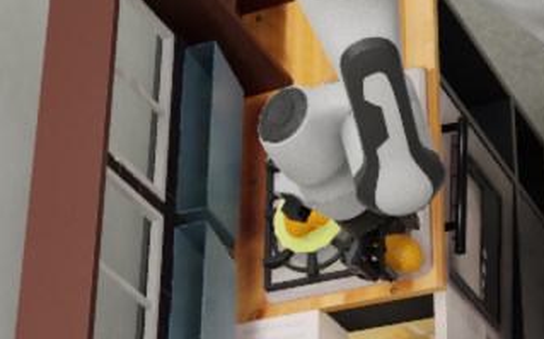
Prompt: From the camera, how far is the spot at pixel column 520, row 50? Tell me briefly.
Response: Somewhere near 2.96 meters.

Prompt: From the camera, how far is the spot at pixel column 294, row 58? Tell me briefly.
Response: Somewhere near 2.41 meters.

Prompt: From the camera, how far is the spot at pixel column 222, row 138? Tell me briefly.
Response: Somewhere near 2.24 meters.

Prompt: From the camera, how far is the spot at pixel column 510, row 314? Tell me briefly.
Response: Somewhere near 2.48 meters.

